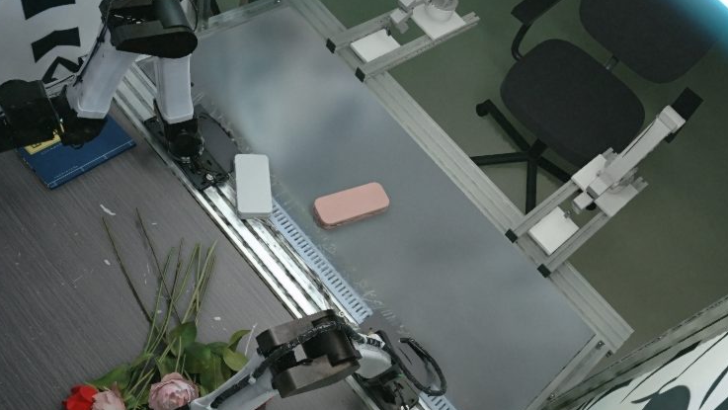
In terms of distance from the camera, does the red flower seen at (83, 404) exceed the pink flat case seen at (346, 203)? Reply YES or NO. NO
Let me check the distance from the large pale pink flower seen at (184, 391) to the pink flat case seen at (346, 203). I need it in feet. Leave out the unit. 1.7
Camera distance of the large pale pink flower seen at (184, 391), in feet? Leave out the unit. 3.8
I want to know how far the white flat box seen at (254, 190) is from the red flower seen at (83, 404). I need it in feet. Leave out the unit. 1.7
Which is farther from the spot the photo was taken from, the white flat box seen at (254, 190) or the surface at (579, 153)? surface at (579, 153)
